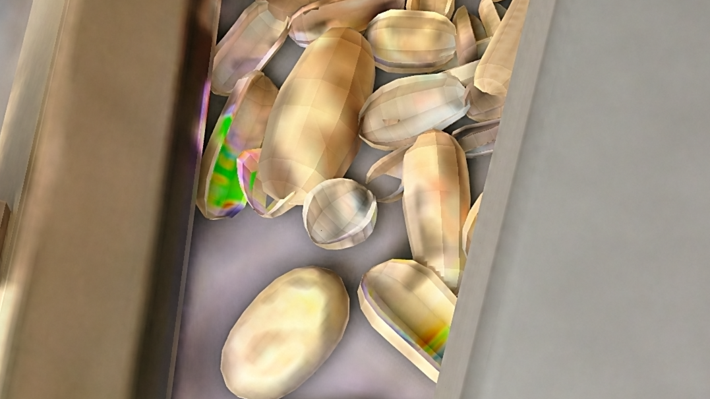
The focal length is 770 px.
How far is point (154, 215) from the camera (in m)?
0.159
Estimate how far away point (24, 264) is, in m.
0.138
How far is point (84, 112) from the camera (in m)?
0.154
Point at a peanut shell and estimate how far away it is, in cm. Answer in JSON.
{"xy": [310, 334], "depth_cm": 16.0}
